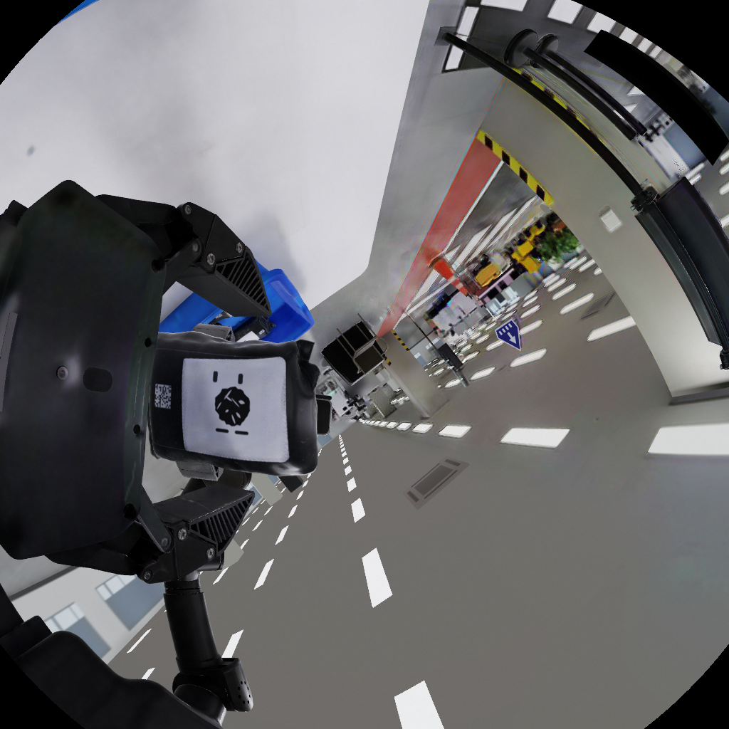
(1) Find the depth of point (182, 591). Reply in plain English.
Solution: It's roughly 408 mm from the lens.
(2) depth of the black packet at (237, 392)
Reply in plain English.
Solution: The black packet at (237, 392) sits about 165 mm away.
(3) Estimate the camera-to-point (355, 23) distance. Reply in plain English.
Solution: Point (355, 23) sits about 173 mm away.
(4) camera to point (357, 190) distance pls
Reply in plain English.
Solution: Its depth is about 473 mm.
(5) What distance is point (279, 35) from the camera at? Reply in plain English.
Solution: Point (279, 35) sits about 154 mm away.
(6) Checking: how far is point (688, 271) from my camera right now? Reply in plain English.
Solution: I'd estimate 724 mm.
